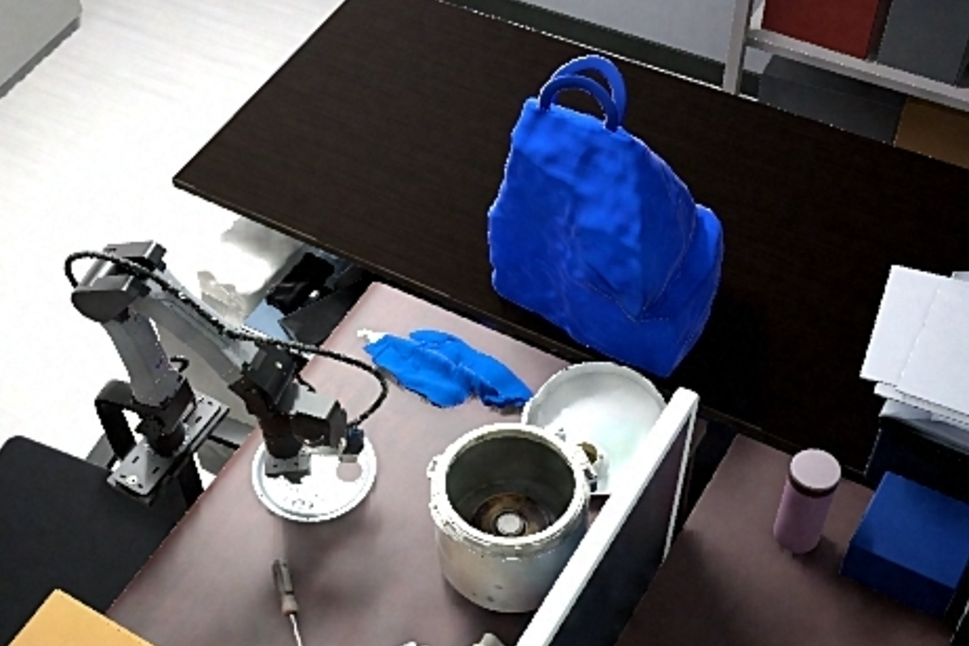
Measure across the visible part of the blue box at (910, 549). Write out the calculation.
Physical size ≈ 15.7 cm
Edges: (889, 597), (937, 491)
Apparent size = √((937 - 889)² + (597 - 491)²) = 116 px
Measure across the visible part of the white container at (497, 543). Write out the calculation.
Physical size ≈ 25.4 cm
Edges: (483, 605), (524, 425)
Apparent size = √((524 - 483)² + (605 - 425)²) = 185 px
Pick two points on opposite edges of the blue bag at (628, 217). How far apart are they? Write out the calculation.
Physical size ≈ 36.2 cm
Edges: (506, 161), (722, 260)
Apparent size = √((722 - 506)² + (260 - 161)²) = 238 px
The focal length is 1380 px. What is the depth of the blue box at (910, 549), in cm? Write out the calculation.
Depth = focal length · physical size / apparent size = 1380 · 15.7 / 116 = 186.8 cm
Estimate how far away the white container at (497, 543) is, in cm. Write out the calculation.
Depth = focal length · physical size / apparent size = 1380 · 25.4 / 185 = 189.5 cm
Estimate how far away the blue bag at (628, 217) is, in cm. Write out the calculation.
Depth = focal length · physical size / apparent size = 1380 · 36.2 / 238 = 209.9 cm
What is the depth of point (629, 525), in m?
1.73
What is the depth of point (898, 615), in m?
1.86
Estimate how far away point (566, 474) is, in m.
1.90
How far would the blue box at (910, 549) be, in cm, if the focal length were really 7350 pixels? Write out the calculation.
Depth = focal length · physical size / apparent size = 7350 · 15.7 / 116 = 994.8 cm
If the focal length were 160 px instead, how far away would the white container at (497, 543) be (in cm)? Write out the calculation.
Depth = focal length · physical size / apparent size = 160 · 25.4 / 185 = 22.0 cm
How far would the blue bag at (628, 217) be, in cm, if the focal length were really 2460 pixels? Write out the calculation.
Depth = focal length · physical size / apparent size = 2460 · 36.2 / 238 = 374.2 cm
